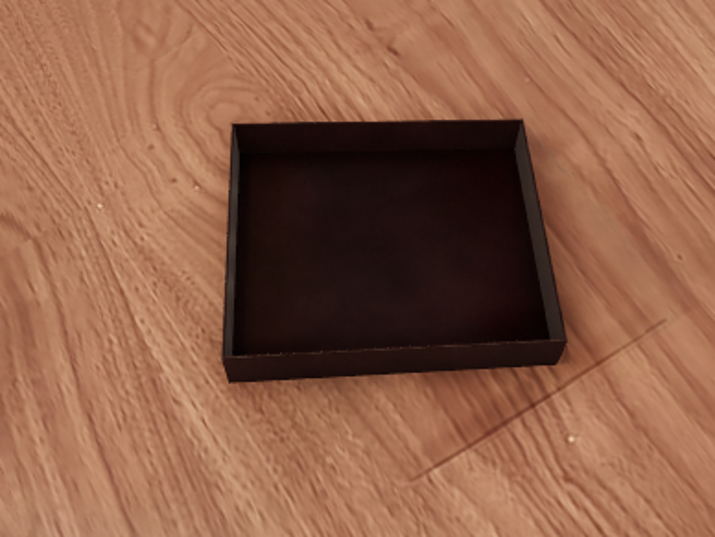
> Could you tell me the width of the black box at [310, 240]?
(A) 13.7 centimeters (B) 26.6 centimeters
(A)
